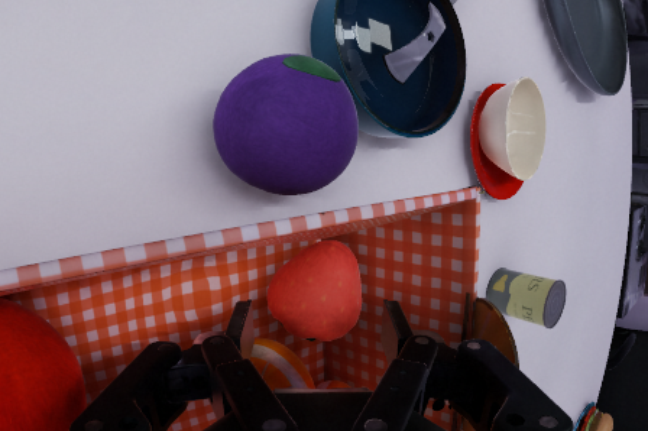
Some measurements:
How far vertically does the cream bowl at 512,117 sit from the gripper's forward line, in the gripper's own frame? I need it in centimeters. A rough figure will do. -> About 10 cm up.
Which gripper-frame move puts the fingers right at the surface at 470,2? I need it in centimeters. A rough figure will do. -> Move the gripper 13 cm to the right, 20 cm up and 16 cm forward.
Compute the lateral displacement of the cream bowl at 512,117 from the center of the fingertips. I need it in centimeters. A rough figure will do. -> Best guess: 17 cm to the right.
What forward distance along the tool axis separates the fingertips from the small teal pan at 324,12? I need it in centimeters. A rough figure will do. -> 5 cm more.
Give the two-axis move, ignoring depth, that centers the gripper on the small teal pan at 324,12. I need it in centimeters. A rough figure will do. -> The move is 0 cm to the right and 15 cm up.
